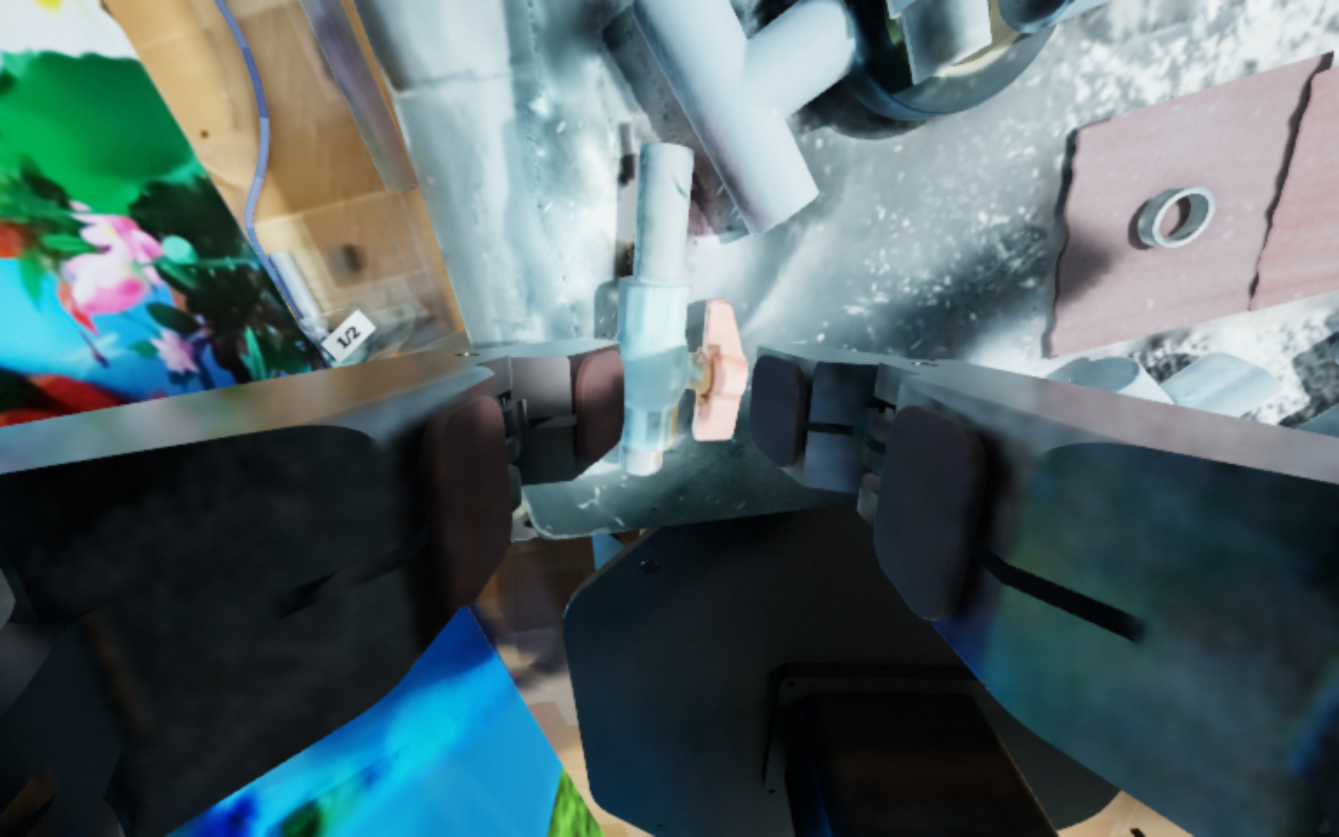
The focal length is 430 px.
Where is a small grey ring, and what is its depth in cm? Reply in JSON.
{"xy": [1153, 217], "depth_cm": 16.4}
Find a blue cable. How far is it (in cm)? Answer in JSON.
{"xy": [250, 60], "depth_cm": 38.4}
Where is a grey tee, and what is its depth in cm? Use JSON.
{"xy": [705, 74], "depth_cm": 13.5}
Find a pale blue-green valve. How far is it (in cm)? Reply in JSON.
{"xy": [656, 358], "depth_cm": 17.0}
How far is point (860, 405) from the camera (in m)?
0.102
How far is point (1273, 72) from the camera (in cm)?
14.8
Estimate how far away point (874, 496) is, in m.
0.094
